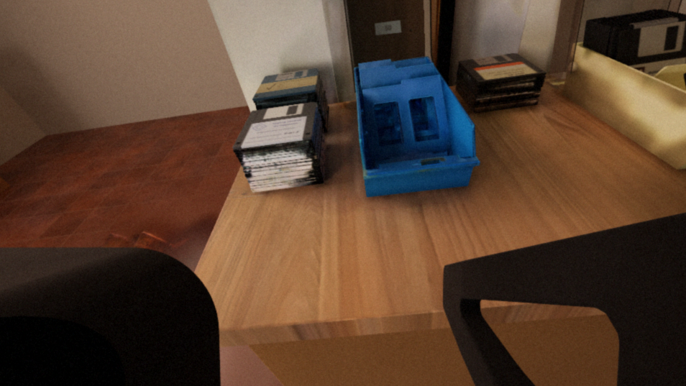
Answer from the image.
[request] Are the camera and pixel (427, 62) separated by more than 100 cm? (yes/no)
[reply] no
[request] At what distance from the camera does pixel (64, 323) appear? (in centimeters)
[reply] Close to 2.1 cm.
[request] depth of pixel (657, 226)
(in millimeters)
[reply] Roughly 31 mm.
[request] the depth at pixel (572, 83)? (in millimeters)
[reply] Approximately 418 mm.
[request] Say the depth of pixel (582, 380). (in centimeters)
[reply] It's 40.1 cm away.
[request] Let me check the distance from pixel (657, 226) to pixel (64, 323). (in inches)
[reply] Approximately 2.2 in.
